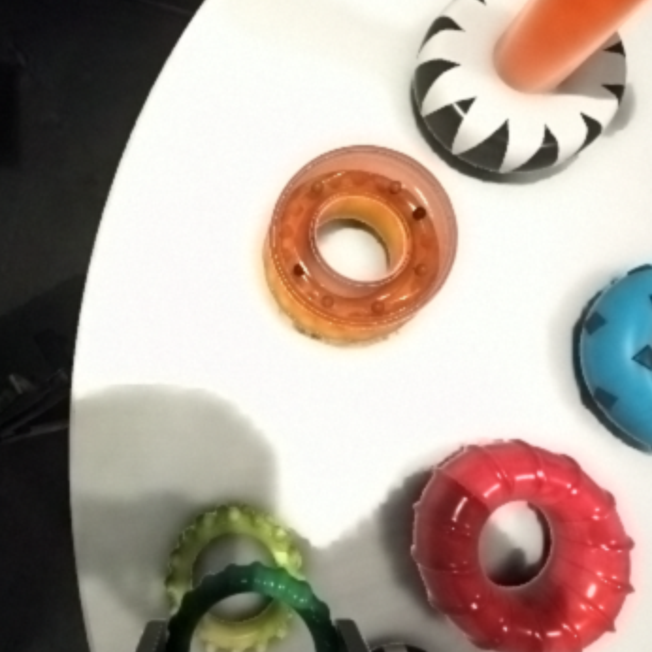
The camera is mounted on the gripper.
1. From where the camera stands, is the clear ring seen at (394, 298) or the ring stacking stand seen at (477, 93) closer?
clear ring
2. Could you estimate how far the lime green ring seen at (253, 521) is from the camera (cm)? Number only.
15.6
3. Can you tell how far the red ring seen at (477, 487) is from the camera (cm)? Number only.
17.2
